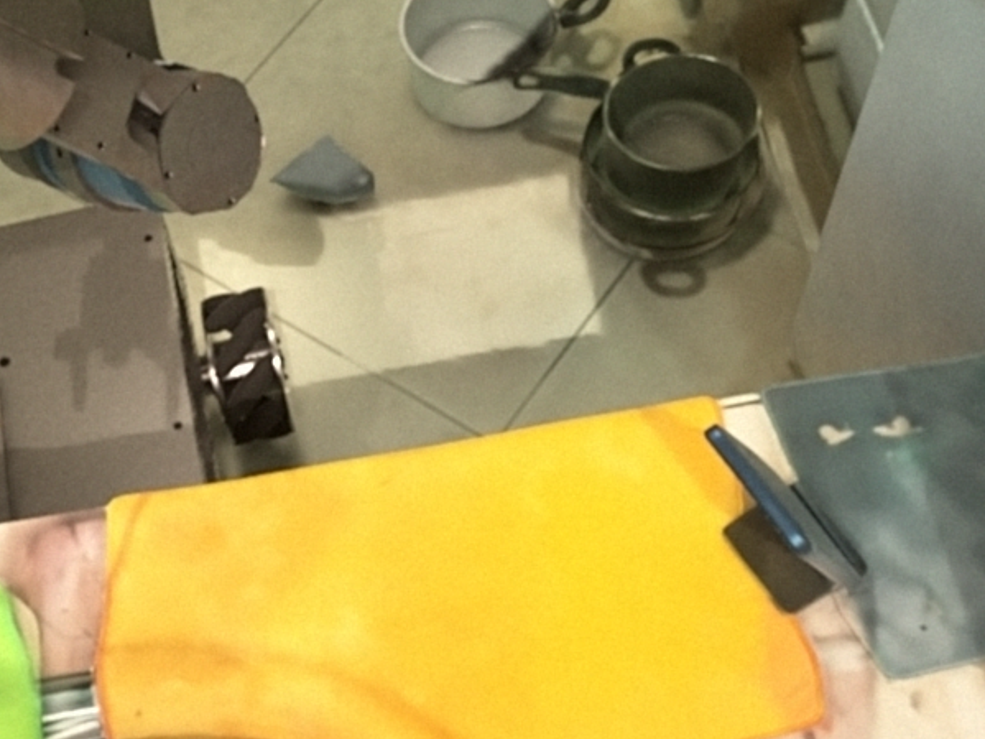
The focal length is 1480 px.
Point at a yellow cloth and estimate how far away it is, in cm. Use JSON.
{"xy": [263, 650], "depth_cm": 77.6}
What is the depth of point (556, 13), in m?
1.924
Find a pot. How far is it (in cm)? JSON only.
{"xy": [480, 33], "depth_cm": 206.1}
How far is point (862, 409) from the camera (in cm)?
80.3
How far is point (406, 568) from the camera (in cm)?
79.1
